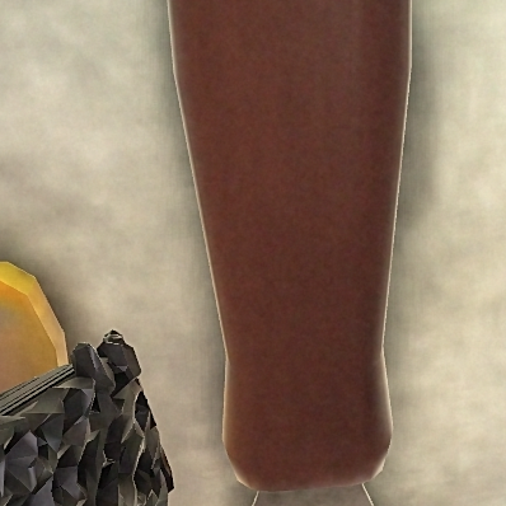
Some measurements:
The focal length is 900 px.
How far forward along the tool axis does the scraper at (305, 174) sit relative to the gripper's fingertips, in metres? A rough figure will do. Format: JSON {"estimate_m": 0.02}
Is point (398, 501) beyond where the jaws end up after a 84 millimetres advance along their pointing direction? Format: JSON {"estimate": false}
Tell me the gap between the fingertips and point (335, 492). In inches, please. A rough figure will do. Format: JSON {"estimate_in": 2}
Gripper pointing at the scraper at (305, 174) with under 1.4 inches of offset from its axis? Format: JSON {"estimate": true}
